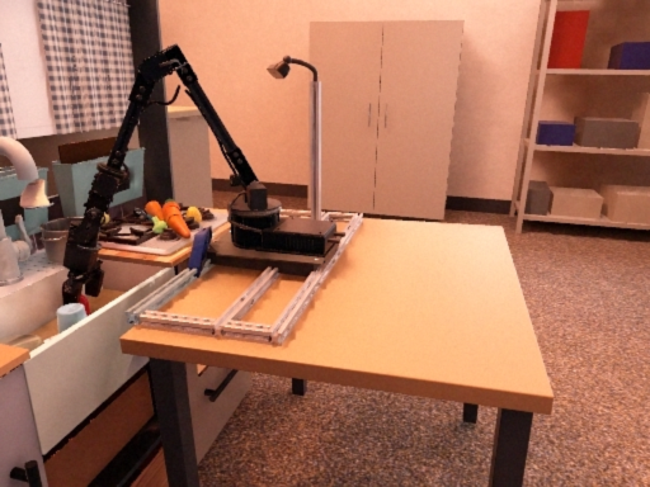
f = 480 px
d(the large orange carrot at pixel column 168, row 209, point column 230, row 289):
32.7 cm.
the large orange carrot at pixel column 168, row 209 minus the tap lever at pixel column 23, row 245 depth:
22.5 cm.
depth of the tap spout at pixel column 28, row 201:
69.4 cm.
Euclidean distance the tap lever at pixel column 23, row 245 to the tap spout at pixel column 28, row 201:
15.7 cm.
